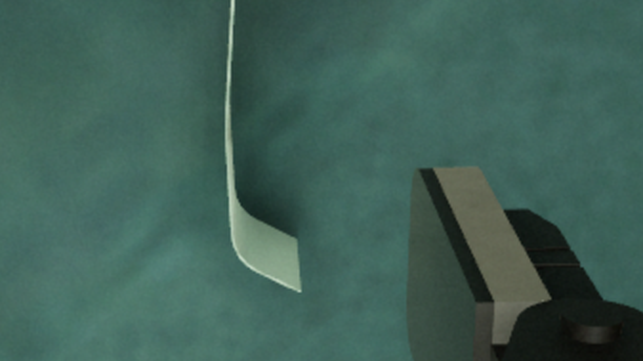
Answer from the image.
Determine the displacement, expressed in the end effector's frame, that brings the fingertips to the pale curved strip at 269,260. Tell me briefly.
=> Go 0.010 m right, 0.021 m down and 0.048 m forward.
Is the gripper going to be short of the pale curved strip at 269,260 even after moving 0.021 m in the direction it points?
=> yes
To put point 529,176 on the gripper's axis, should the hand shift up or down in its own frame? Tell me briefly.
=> The gripper should go down.
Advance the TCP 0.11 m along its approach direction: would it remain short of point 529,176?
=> no
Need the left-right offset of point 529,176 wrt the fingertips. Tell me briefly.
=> It's 0.050 m right.
